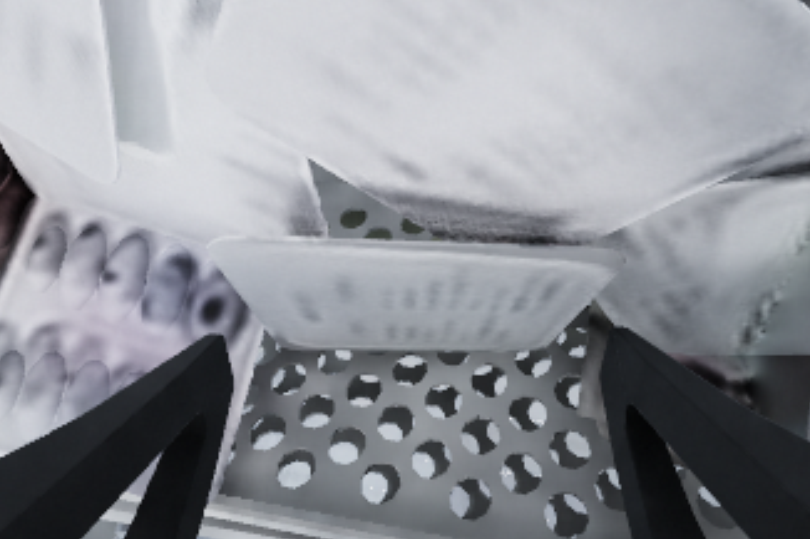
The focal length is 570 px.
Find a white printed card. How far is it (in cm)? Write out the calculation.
Pixel: (376, 276)
Endpoints: (236, 291), (590, 299)
Span in the image = sqrt((590 - 236)^2 + (299 - 291)^2) = 354 px
Real span ≈ 6.4 cm
Distance = focal length * real span / span in the image = 570 * 6.4 / 354 = 10.3 cm
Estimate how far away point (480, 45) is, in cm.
6.9
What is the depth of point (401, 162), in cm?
9.1
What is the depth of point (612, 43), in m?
0.063
